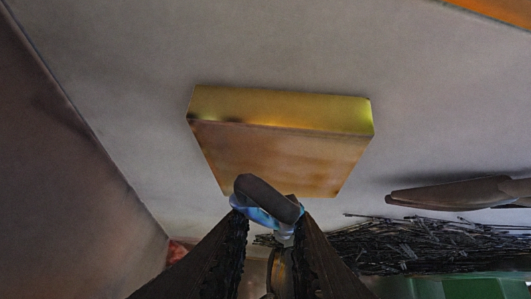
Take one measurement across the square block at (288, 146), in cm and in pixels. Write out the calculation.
Actual size ≈ 6.7 cm
Edge pixels: (195, 139), (364, 152)
Size in the image = √((364 − 195)² + (152 − 139)²) = 169 px
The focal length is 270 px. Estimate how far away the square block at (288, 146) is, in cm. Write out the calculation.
Distance from the camera = focal length × actual size / size in the image = 270 × 6.7 / 169 = 10.7 cm
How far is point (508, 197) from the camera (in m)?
0.147
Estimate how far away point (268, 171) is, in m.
0.126
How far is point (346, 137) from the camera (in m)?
0.098
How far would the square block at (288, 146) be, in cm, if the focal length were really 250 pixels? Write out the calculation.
Distance from the camera = focal length × actual size / size in the image = 250 × 6.7 / 169 = 9.9 cm
